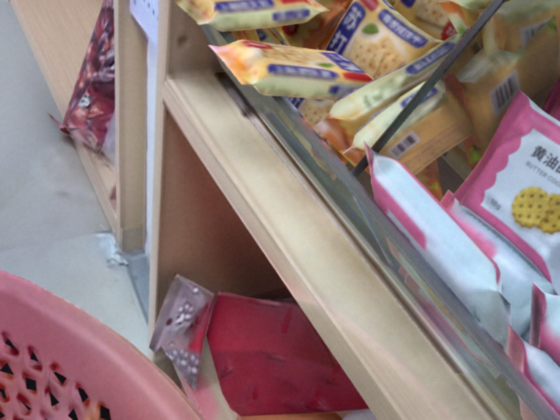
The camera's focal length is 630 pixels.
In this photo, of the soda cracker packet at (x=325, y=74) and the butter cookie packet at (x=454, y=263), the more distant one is the soda cracker packet.
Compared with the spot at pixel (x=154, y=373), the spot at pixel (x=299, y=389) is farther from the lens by 0.23 m.
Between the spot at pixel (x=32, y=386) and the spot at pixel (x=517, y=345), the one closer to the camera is the spot at pixel (x=517, y=345).
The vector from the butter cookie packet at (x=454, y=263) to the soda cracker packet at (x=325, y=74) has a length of 0.12 m.
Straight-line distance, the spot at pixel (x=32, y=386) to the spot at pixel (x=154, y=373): 0.17 m.
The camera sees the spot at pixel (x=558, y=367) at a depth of 0.20 m.
